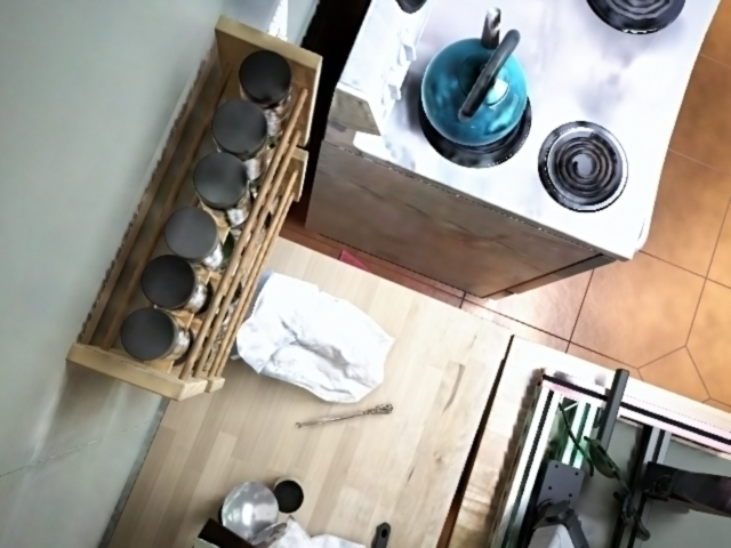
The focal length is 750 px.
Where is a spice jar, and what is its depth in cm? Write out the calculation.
Position in the image: (173, 337)
Endpoints: (142, 360), (166, 312)
Apparent size = sqrt((166 - 142)^2 + (360 - 312)^2) = 54 px
Real size: about 4.2 cm
Depth = focal length * real size / apparent size = 750 * 4.2 / 54 = 58.3 cm
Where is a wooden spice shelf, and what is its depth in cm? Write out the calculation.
Position in the image: (235, 37)
Endpoints: (130, 384), (274, 36)
Apparent size = sqrt((274 - 130)^2 + (384 - 36)^2) = 377 px
Real size: about 32.4 cm
Depth = focal length * real size / apparent size = 750 * 32.4 / 377 = 64.5 cm
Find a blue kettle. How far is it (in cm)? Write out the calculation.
Position in the image: (472, 121)
Endpoints: (434, 126), (513, 56)
Apparent size = sqrt((513 - 434)^2 + (126 - 56)^2) = 106 px
Real size: about 18.7 cm
Depth = focal length * real size / apparent size = 750 * 18.7 / 106 = 132.3 cm
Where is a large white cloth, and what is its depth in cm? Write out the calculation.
Position in the image: (340, 333)
Endpoints: (298, 385), (334, 296)
Apparent size = sqrt((334 - 298)^2 + (385 - 296)^2) = 96 px
Real size: about 16.2 cm
Depth = focal length * real size / apparent size = 750 * 16.2 / 96 = 126.6 cm
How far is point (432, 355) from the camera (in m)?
1.368
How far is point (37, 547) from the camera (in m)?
0.789
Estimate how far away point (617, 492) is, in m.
1.414
